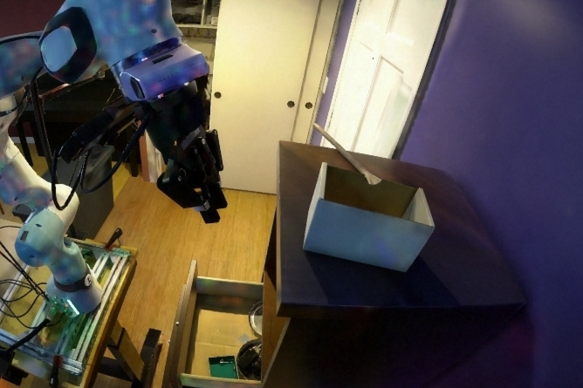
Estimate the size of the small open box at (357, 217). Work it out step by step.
True size ≈ 14.9 cm
Endpoints: (309, 205), (429, 237)
Apparent size = √((429 - 309)² + (237 - 205)²) = 124 px
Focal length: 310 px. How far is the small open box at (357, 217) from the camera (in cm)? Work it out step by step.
Distance from the camera = focal length × true size / apparent size = 310 × 14.9 / 124 = 37.2 cm
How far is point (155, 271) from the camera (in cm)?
204.3
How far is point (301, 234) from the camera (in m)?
0.402
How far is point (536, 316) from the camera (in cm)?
36.1
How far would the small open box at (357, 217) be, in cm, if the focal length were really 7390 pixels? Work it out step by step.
Distance from the camera = focal length × true size / apparent size = 7390 × 14.9 / 124 = 888.0 cm
